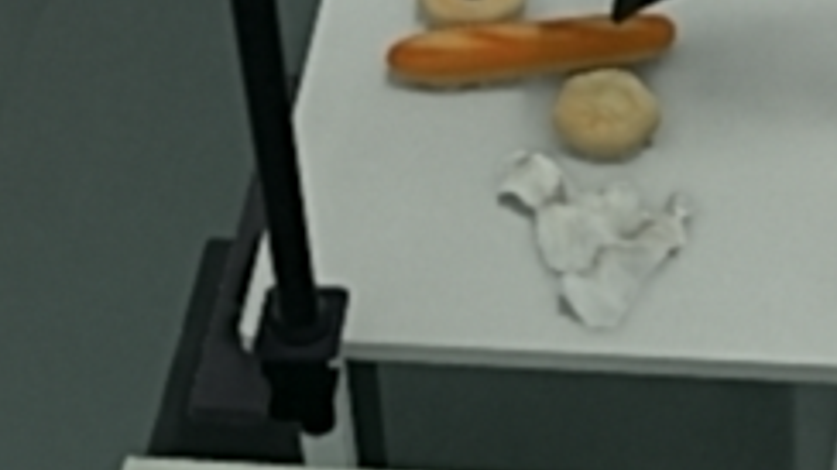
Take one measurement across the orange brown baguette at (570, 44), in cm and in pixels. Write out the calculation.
True size ~ 28.1 cm
Opposite edges: (387, 62), (675, 35)
Size in the image = sqrt((675 - 387)**2 + (62 - 35)**2) = 289 px
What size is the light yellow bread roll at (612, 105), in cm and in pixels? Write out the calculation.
True size ~ 8.8 cm
Opposite edges: (573, 145), (637, 81)
Size in the image = sqrt((637 - 573)**2 + (145 - 81)**2) = 91 px
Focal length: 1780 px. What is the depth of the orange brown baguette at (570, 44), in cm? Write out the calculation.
Depth = focal length * true size / size in the image = 1780 * 28.1 / 289 = 173.1 cm
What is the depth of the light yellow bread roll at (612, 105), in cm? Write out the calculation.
Depth = focal length * true size / size in the image = 1780 * 8.8 / 91 = 172.1 cm
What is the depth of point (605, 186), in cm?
160.7
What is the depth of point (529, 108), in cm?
170.1
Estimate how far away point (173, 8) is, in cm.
310.4
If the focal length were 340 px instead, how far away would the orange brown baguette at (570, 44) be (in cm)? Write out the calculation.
Depth = focal length * true size / size in the image = 340 * 28.1 / 289 = 33.1 cm
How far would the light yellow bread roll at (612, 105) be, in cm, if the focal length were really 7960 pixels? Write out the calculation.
Depth = focal length * true size / size in the image = 7960 * 8.8 / 91 = 769.8 cm
